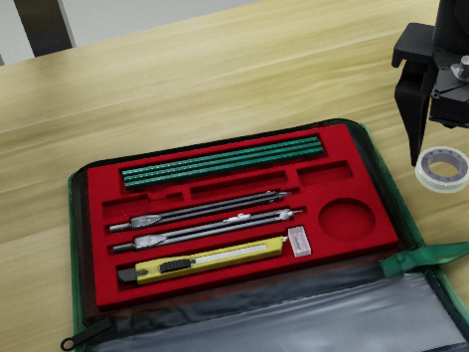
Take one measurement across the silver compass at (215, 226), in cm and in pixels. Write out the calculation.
True size ≈ 15.2 cm
Edges: (112, 248), (297, 210)
Size in pixels = sqrt((297 - 112)^2 + (248 - 210)^2) = 189 px
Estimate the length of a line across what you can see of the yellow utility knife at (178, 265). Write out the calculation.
True size ≈ 13.1 cm
Edges: (119, 278), (285, 243)
Size in pixels = sqrt((285 - 119)^2 + (278 - 243)^2) = 170 px
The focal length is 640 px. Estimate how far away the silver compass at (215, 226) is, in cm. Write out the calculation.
Distance = focal length * true size / size in pixels = 640 * 15.2 / 189 = 51.5 cm
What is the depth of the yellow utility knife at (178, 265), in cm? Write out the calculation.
Distance = focal length * true size / size in pixels = 640 * 13.1 / 170 = 49.3 cm
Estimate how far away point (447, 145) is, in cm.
62.3
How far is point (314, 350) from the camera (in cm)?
44.9
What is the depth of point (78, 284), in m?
0.504
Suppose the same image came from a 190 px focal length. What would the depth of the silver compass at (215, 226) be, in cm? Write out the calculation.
Distance = focal length * true size / size in pixels = 190 * 15.2 / 189 = 15.3 cm
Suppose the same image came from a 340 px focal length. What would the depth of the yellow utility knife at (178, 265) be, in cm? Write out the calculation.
Distance = focal length * true size / size in pixels = 340 * 13.1 / 170 = 26.2 cm
